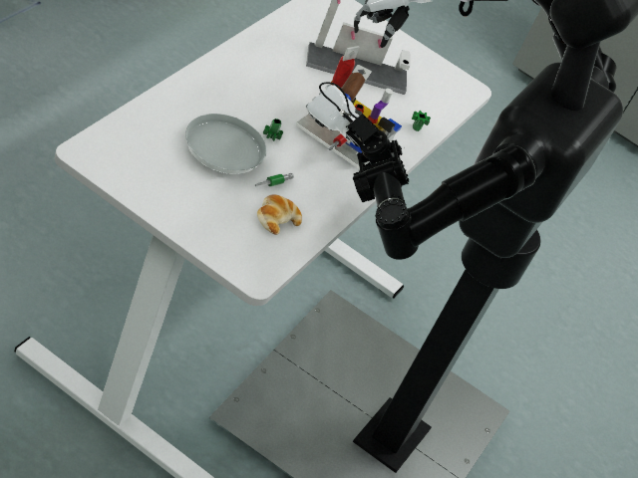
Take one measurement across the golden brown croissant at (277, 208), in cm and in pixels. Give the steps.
Actual span ≈ 6.8 cm
Opposite edges: (271, 194), (283, 223)
Span in pixels = √((283 − 271)² + (223 − 194)²) = 31 px
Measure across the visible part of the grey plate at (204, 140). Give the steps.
Actual span ≈ 18.6 cm
Opposite edges: (188, 125), (261, 162)
Span in pixels = √((261 − 188)² + (162 − 125)²) = 82 px
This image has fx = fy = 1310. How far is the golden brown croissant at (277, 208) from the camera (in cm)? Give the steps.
Distance from the camera = focal length × actual span ÷ span in pixels = 1310 × 6.8 ÷ 31 = 287.4 cm
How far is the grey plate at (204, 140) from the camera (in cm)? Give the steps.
Distance from the camera = focal length × actual span ÷ span in pixels = 1310 × 18.6 ÷ 82 = 297.1 cm
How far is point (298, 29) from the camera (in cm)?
339.1
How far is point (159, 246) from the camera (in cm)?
282.4
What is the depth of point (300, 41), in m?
3.356
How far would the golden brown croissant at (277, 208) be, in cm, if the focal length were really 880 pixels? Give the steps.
Distance from the camera = focal length × actual span ÷ span in pixels = 880 × 6.8 ÷ 31 = 193.0 cm
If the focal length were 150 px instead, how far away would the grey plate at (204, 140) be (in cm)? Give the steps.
Distance from the camera = focal length × actual span ÷ span in pixels = 150 × 18.6 ÷ 82 = 34.0 cm
